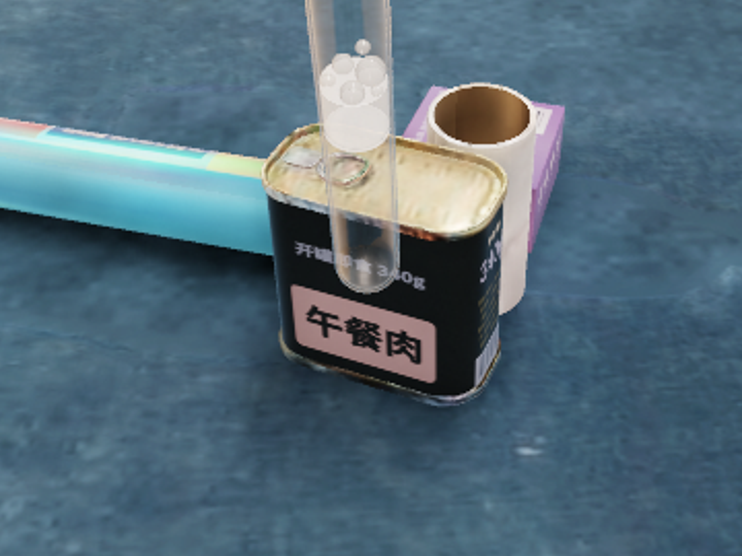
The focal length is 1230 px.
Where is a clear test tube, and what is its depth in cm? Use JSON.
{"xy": [351, 21], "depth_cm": 29.2}
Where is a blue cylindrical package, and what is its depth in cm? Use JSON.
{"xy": [231, 215], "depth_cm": 56.4}
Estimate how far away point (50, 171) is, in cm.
58.6
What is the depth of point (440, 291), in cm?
47.2
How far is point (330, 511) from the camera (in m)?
0.470
